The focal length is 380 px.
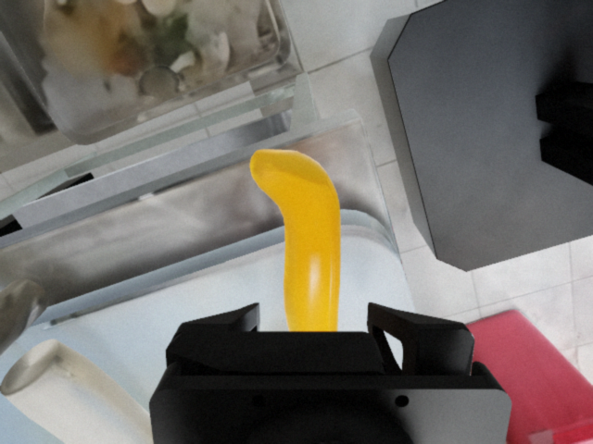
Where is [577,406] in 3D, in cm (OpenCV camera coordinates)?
(70.1, 46.1, 95.5)

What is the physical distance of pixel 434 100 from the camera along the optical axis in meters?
0.779

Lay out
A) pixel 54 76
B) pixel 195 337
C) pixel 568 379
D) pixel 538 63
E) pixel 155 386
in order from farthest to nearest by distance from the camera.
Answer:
pixel 568 379
pixel 538 63
pixel 54 76
pixel 155 386
pixel 195 337

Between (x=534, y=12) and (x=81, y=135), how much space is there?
2.643 feet

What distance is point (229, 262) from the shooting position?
221mm

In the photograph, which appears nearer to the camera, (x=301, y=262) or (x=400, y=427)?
(x=400, y=427)

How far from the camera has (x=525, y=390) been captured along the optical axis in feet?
3.419

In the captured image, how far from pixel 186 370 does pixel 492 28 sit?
83.4 centimetres

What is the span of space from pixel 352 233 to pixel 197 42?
0.428 meters

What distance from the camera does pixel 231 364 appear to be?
0.398 ft

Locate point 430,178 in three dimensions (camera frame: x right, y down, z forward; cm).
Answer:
(29.7, -9.6, 85.1)

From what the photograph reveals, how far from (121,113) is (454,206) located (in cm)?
70.7

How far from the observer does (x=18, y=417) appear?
27.4 centimetres

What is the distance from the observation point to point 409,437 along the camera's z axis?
0.109m

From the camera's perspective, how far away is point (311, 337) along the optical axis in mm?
130

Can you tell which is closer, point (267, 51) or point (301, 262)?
point (301, 262)

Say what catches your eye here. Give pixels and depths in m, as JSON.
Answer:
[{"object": "large knife", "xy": [275, 176], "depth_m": 0.169}]

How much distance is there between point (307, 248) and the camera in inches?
7.27
